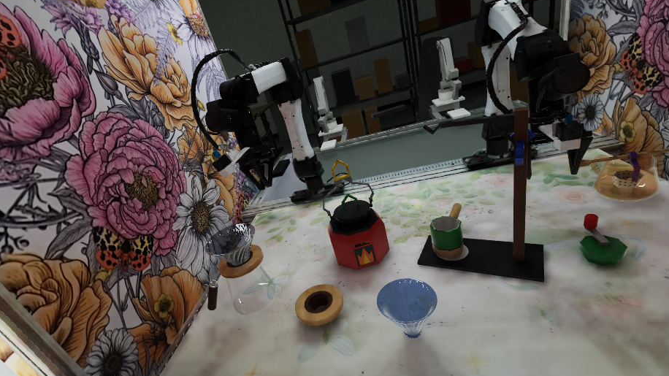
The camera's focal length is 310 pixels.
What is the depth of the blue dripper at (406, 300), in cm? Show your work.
True size ≈ 9.1 cm
Edges: (388, 283), (427, 319)
Size in the image = √((427 - 388)² + (319 - 283)²) = 53 px
Distance from the camera = focal length × true size / size in the image = 310 × 9.1 / 53 = 53.2 cm
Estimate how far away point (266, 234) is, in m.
0.999
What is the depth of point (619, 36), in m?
0.833
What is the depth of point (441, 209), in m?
0.841
